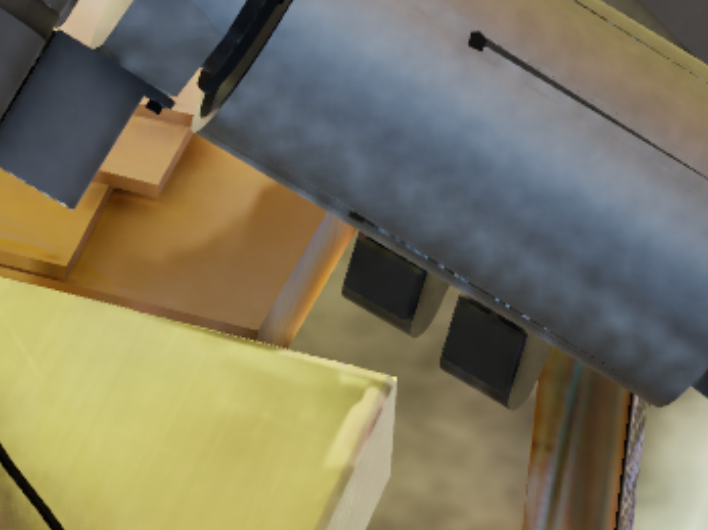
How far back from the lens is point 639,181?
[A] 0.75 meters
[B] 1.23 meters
[B]
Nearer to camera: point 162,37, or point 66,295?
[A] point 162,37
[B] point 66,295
[A]
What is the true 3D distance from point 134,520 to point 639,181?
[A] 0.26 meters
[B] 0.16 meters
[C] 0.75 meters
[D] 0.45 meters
[D]
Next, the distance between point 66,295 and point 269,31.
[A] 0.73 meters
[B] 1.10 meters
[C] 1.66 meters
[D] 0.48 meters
[D]
